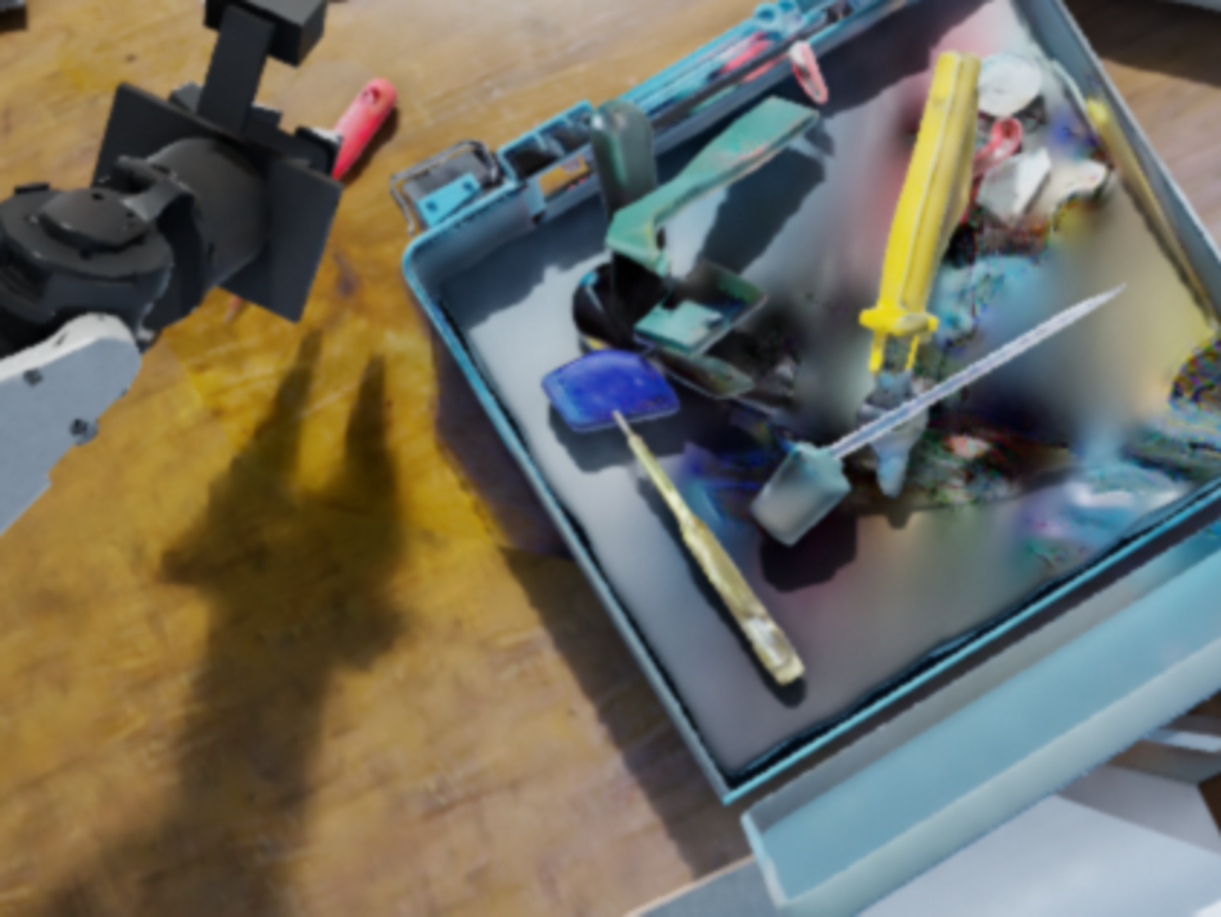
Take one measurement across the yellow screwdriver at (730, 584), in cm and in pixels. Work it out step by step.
Real size ~ 14.5 cm
Edge pixels: (615, 411), (794, 679)
Size in the image = sqrt((794 - 615)**2 + (679 - 411)**2) = 322 px
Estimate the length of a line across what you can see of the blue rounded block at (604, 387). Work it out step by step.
Real size ~ 5.2 cm
Edge pixels: (550, 399), (662, 376)
Size in the image = sqrt((662 - 550)**2 + (399 - 376)**2) = 114 px
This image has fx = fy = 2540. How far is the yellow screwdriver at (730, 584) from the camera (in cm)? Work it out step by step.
Distance from the camera = focal length * real size / size in the image = 2540 * 14.5 / 322 = 114.4 cm
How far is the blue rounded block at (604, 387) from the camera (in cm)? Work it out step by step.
Distance from the camera = focal length * real size / size in the image = 2540 * 5.2 / 114 = 115.9 cm
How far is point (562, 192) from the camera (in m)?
1.153
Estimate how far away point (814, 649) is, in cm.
115.6
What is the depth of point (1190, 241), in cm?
115.0
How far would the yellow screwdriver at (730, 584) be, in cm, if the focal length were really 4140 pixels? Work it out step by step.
Distance from the camera = focal length * real size / size in the image = 4140 * 14.5 / 322 = 186.4 cm
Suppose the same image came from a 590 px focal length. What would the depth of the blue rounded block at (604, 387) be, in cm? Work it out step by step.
Distance from the camera = focal length * real size / size in the image = 590 * 5.2 / 114 = 26.9 cm
